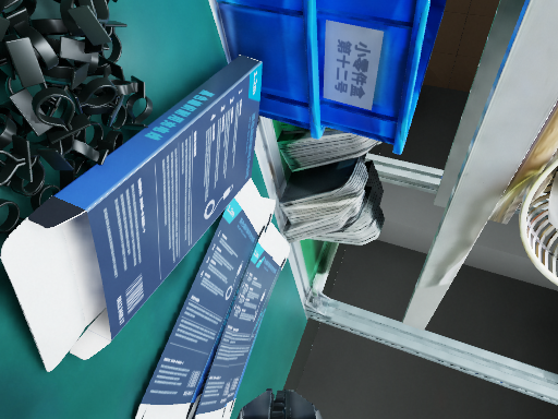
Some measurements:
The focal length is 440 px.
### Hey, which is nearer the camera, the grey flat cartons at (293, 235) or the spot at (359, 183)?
spot at (359, 183)

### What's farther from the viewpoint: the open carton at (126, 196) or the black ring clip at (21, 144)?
open carton

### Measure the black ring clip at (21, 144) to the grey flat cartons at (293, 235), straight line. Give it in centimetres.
38.9

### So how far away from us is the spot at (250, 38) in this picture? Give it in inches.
11.0

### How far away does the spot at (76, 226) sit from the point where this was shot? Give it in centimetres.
18.7

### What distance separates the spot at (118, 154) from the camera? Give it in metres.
0.191

